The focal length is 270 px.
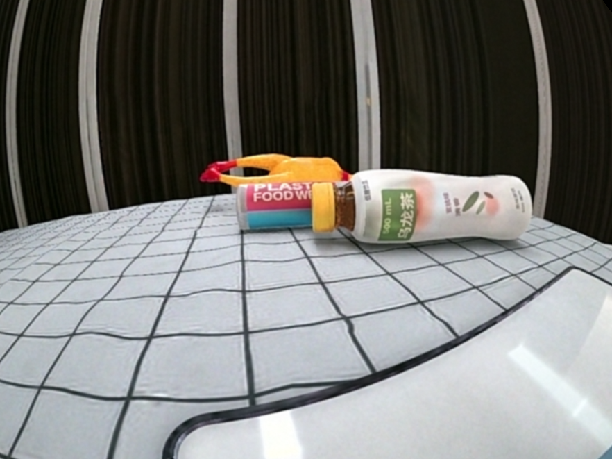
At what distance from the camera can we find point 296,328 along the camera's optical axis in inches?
4.79

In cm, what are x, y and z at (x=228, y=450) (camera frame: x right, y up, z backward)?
(-2.1, -6.3, -5.7)

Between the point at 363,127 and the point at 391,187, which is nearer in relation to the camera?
the point at 391,187

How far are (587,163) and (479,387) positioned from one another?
0.899m

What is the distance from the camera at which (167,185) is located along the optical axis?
2.261 feet

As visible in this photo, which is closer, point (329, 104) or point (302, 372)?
point (302, 372)

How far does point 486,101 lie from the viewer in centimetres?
55.1

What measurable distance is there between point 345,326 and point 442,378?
5.3cm

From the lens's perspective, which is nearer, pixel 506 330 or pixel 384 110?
pixel 506 330

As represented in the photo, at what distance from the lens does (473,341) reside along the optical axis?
0.098 meters

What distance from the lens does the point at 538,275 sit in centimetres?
15.8

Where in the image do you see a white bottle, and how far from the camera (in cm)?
(397, 204), 19.6 cm

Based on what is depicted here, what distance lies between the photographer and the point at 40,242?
249 mm

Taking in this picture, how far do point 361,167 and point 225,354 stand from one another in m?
0.616

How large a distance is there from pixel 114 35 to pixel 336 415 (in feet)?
2.662

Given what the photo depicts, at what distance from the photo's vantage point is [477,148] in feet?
1.939

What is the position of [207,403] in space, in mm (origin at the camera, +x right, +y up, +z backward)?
(-34, -61, -77)

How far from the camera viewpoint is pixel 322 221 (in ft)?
0.694
